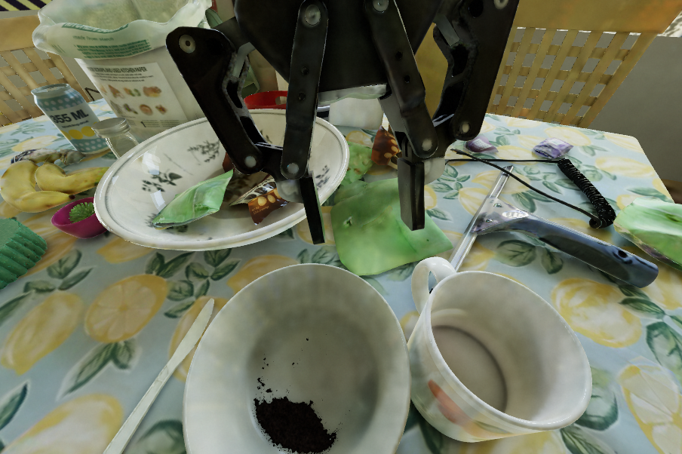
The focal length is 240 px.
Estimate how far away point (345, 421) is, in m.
0.18
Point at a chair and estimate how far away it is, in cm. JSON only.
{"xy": [643, 14], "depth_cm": 66.9}
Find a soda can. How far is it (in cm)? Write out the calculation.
Location: (58, 110)
Opposite edges: (58, 129), (87, 104)
Apparent size = sqrt((87 - 58)^2 + (129 - 104)^2) = 38 px
Physical size: about 7.0 cm
Distance from the camera = focal length * physical size / apparent size = 240 * 7.0 / 38 = 44.2 cm
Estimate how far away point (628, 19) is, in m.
0.69
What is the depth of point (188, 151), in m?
0.42
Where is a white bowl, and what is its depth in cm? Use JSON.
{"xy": [290, 332], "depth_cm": 23.0}
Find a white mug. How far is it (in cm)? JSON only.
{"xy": [517, 367], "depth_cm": 17.8}
